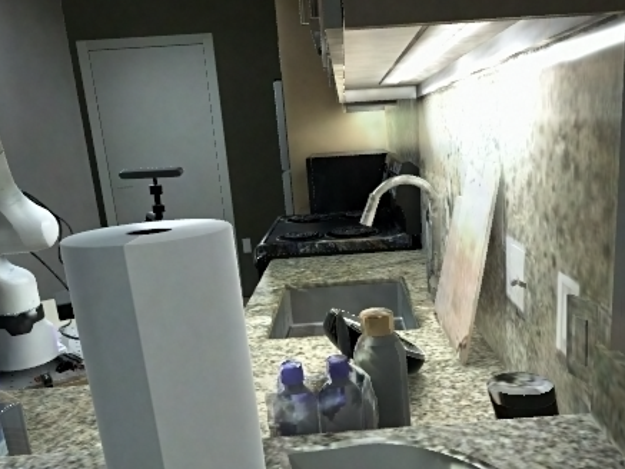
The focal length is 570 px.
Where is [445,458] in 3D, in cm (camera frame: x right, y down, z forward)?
(13.7, 23.0, 56.1)

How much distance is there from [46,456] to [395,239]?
5.490 ft

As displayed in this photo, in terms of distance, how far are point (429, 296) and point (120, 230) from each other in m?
1.15

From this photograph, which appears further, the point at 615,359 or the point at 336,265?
the point at 336,265

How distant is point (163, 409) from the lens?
1.682ft

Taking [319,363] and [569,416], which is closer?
[569,416]

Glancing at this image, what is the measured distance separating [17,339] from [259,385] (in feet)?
2.28

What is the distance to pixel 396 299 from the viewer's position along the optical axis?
6.145 ft

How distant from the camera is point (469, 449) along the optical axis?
2.055ft

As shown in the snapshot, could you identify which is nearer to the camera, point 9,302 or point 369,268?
point 9,302

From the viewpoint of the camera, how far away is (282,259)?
7.408 feet

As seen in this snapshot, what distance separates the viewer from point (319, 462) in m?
0.59

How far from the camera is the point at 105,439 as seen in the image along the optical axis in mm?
543

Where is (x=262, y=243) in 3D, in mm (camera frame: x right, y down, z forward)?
(-195, 40, 2299)

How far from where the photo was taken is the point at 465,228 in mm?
1224

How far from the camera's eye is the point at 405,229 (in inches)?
88.36

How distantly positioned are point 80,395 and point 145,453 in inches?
28.47
